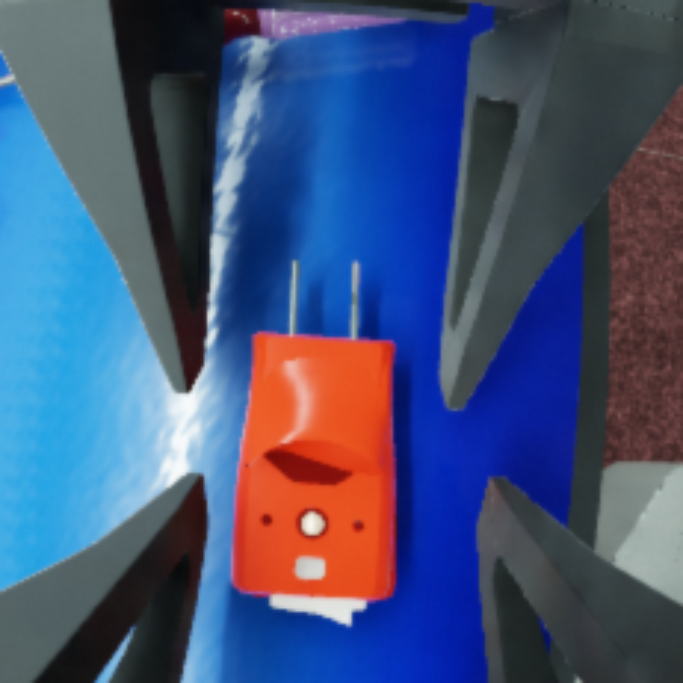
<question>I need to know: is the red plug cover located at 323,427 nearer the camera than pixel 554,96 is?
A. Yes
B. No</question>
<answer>B. No</answer>
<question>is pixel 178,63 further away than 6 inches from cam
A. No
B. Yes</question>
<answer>A. No</answer>
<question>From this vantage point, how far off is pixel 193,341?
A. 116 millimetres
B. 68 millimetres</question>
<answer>A. 116 millimetres</answer>
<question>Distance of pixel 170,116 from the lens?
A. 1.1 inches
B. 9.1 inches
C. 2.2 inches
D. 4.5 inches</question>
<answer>D. 4.5 inches</answer>
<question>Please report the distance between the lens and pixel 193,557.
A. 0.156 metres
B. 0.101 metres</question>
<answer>B. 0.101 metres</answer>
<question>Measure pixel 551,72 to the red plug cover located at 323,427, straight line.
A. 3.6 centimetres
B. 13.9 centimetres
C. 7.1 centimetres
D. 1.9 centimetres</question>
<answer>C. 7.1 centimetres</answer>
